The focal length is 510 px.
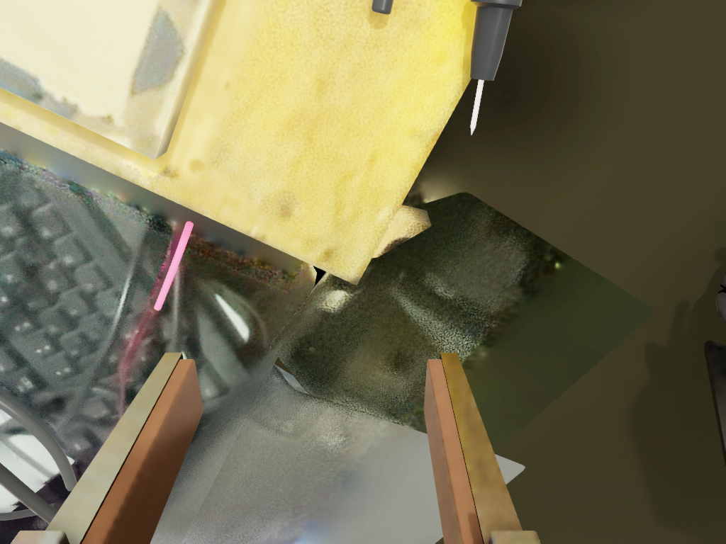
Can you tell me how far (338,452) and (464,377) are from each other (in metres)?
0.36

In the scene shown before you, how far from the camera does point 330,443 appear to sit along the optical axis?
1.411 ft

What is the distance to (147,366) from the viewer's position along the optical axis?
32.8 centimetres

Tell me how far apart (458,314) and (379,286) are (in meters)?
0.05

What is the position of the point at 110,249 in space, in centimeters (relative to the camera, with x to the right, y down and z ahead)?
(-14.4, -1.3, 29.0)

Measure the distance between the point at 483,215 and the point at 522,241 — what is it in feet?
0.10

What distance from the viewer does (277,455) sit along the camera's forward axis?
0.44 metres

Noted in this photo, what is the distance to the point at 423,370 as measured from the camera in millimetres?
341

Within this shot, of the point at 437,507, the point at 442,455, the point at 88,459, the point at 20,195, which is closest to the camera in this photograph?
the point at 442,455

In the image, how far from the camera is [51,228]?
11.19 inches

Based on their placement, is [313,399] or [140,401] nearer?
[140,401]

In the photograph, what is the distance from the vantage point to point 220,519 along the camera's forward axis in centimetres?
47.2

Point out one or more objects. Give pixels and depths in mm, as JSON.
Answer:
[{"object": "black multimeter probe", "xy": [498, 22], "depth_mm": 142}]

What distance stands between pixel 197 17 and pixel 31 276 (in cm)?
22.9

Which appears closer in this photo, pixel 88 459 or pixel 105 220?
pixel 105 220

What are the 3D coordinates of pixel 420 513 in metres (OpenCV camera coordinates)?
(0.053, 0.222, 0.468)

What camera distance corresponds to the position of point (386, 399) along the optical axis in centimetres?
35.1

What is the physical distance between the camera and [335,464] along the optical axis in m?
0.44
